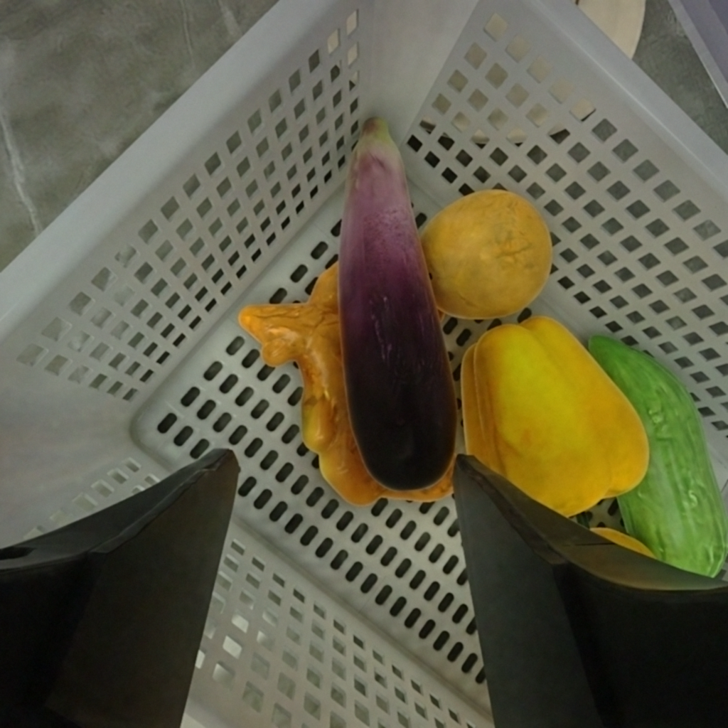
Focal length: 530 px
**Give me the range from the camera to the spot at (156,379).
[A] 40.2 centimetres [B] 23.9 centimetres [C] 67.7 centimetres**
B

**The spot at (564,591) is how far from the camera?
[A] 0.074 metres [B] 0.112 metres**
A

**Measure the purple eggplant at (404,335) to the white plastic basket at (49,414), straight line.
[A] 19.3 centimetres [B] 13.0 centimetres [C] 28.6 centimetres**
B

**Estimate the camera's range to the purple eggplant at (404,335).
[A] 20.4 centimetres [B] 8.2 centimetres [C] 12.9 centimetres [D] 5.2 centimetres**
A

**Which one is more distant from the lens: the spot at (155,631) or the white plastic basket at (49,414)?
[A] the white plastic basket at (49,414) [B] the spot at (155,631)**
A

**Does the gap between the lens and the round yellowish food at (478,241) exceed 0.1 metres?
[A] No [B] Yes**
B

